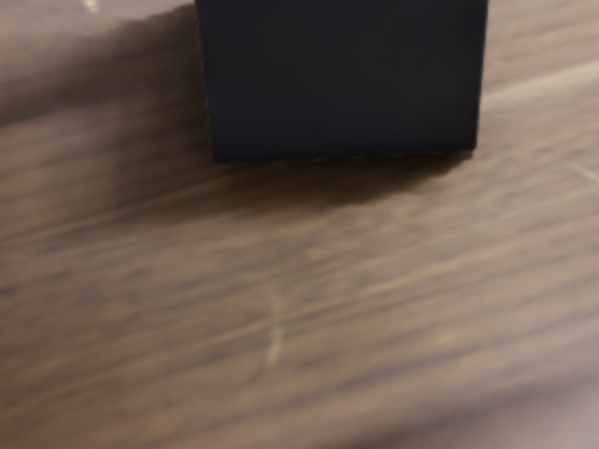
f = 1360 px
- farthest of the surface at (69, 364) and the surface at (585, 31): The surface at (585, 31).
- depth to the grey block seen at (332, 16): 24.0 centimeters.
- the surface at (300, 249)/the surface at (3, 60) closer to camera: The surface at (300, 249).
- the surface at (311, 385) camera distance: 23.2 centimeters.
